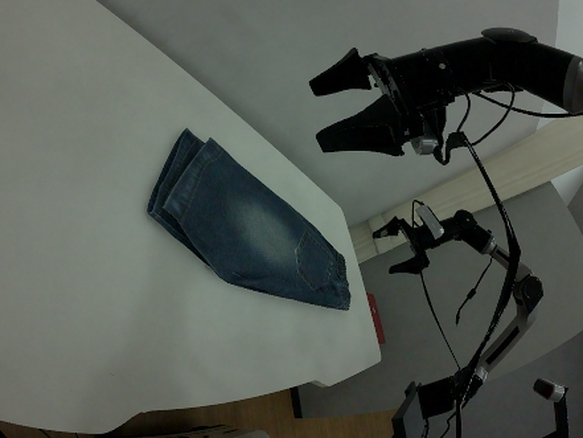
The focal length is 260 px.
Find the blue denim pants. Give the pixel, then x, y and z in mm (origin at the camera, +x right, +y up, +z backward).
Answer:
[226,200], at (-97, 27, -376)

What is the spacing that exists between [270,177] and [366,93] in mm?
371

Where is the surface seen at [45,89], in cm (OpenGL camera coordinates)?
(-29.4, 14.7, -17.5)

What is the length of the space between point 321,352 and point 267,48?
65.8 cm

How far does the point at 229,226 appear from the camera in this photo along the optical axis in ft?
1.190

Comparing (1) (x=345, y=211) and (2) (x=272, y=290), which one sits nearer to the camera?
(2) (x=272, y=290)

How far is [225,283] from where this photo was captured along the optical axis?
0.339 meters

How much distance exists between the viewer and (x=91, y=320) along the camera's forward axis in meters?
0.169

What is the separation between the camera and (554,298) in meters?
0.704

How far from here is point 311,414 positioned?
1187mm

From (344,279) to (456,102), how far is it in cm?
71.5

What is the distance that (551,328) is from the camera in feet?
2.169

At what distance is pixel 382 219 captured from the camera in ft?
4.274

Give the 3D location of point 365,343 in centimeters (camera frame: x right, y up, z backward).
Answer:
(21.1, -36.1, -66.1)

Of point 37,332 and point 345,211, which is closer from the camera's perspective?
point 37,332

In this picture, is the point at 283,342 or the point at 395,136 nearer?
the point at 395,136

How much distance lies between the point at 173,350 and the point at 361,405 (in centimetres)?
128.8

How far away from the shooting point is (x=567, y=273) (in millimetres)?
691
